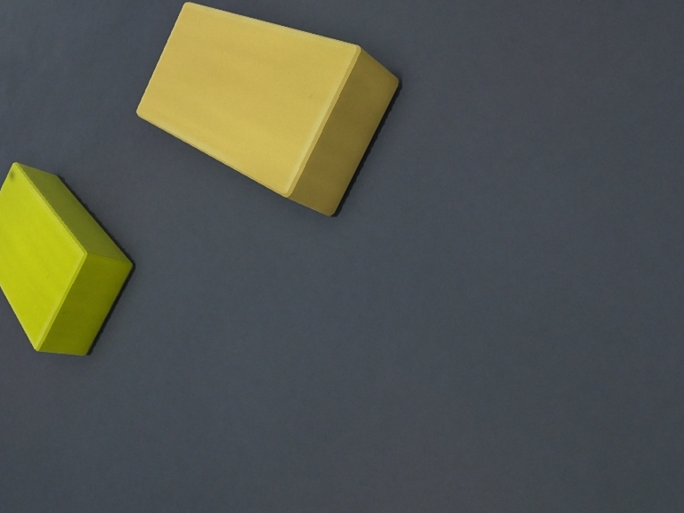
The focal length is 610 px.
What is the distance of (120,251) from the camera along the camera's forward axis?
162mm

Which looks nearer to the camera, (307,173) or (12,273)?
(307,173)

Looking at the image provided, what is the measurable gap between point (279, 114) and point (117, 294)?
0.075 m

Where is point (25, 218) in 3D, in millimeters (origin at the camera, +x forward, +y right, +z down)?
(171, -92, -11)

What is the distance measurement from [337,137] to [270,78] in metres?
0.020

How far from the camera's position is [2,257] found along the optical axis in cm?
17.4

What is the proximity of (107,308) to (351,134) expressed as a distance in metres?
0.087

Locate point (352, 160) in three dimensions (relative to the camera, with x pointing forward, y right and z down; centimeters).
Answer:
(11.9, 0.2, -1.9)

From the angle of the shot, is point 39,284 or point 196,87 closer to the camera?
point 196,87

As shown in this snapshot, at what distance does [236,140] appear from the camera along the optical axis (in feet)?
0.400

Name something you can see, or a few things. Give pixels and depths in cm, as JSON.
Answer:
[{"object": "bright yellow block", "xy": [46, 280], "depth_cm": 15.6}, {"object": "pale yellow block", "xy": [242, 105], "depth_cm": 12.3}]

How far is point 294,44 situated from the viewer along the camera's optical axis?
4.63 inches

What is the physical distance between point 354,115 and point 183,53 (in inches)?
2.04

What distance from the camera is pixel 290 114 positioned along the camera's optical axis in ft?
0.374

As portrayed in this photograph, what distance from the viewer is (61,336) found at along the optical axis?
155 millimetres

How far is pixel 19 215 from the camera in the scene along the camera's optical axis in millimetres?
173

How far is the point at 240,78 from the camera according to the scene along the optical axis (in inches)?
4.94

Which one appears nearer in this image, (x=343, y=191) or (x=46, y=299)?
(x=343, y=191)
